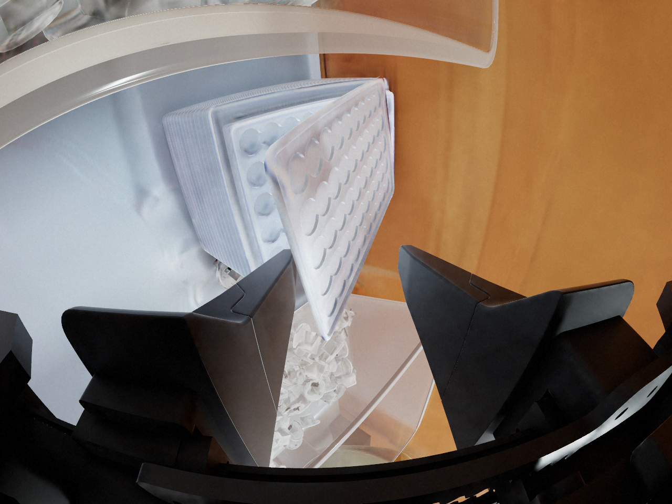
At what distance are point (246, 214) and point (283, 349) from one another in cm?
7.2

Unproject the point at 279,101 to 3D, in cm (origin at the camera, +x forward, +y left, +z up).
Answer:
(12.4, 2.7, 7.1)

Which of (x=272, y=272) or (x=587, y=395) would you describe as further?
(x=272, y=272)

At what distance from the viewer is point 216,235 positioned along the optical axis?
15.9cm

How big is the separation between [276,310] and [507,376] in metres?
0.058

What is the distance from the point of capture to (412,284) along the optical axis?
94 millimetres

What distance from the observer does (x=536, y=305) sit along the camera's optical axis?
0.041m

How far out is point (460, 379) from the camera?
66 millimetres

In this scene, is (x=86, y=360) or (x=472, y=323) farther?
(x=472, y=323)

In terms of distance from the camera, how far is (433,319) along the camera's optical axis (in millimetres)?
81

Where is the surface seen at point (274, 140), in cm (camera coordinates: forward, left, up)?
(12.5, 2.8, 5.1)

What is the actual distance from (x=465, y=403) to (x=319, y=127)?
9.5 centimetres

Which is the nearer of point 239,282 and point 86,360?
point 86,360

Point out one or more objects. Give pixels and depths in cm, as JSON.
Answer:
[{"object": "white tray", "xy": [311, 164], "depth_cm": 9.4}]

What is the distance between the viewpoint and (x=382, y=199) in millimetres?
191

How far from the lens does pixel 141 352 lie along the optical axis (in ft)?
0.116

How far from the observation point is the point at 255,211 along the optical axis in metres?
0.133
